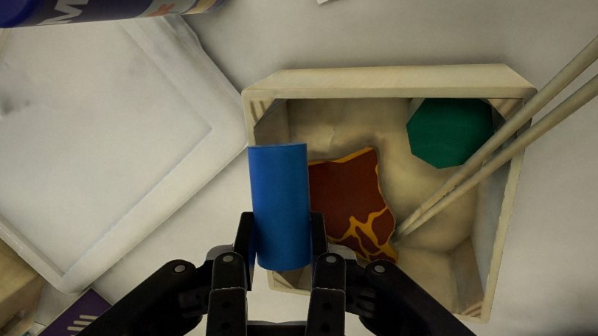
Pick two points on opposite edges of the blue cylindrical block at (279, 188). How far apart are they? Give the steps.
Actual size: about 6.2 cm
Edge pixels: (276, 143), (287, 270)
Size in the image = sqrt((287 - 276)^2 + (270 - 143)^2) = 127 px
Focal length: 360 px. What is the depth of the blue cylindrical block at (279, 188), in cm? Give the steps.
Distance from the camera = focal length * actual size / size in the image = 360 * 6.2 / 127 = 17.6 cm
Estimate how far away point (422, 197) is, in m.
0.244
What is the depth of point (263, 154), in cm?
16.9
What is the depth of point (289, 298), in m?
0.330
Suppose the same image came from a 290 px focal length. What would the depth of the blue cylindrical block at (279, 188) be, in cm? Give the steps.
Distance from the camera = focal length * actual size / size in the image = 290 * 6.2 / 127 = 14.2 cm
